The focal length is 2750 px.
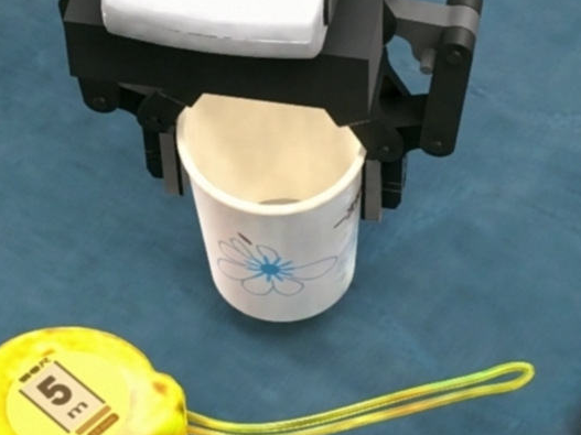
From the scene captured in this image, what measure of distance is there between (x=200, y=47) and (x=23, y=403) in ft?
0.54

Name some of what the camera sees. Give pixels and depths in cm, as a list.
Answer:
- yellow tape measure [34, 405]: 88.9 cm

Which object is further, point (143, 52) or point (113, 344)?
point (113, 344)

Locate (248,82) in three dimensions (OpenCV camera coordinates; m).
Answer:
(-0.012, -0.040, 0.806)

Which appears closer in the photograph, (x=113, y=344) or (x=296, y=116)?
(x=113, y=344)

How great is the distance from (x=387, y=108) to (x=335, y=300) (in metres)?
0.09

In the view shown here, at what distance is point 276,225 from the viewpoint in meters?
0.93

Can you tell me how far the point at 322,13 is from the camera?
77.8 centimetres

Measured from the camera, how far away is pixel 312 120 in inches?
38.76

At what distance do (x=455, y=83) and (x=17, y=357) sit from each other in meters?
0.17

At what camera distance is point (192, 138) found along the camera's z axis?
95.8 centimetres

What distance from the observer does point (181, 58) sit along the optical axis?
2.635 feet

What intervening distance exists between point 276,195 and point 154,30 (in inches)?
9.60

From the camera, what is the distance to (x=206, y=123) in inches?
38.12

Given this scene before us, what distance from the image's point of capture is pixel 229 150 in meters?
0.99

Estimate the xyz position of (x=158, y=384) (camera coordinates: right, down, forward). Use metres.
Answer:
(-0.043, 0.054, 0.893)

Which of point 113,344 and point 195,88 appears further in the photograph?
point 113,344

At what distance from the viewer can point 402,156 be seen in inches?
36.82
